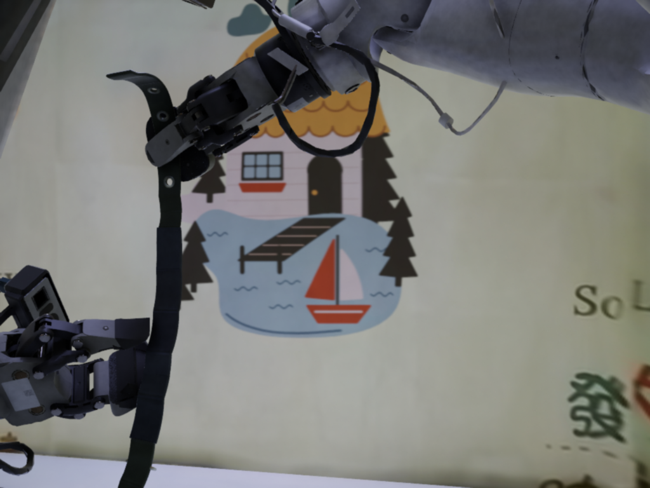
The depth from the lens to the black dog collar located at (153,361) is 0.69 m.
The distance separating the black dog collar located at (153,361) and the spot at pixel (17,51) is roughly 0.43 m.
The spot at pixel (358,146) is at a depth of 0.64 m.
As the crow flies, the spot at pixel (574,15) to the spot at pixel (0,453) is 0.86 m.
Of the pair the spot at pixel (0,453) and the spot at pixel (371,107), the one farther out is the spot at pixel (0,453).
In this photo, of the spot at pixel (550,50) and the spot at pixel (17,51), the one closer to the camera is the spot at pixel (17,51).
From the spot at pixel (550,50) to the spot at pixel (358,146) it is 0.17 m.
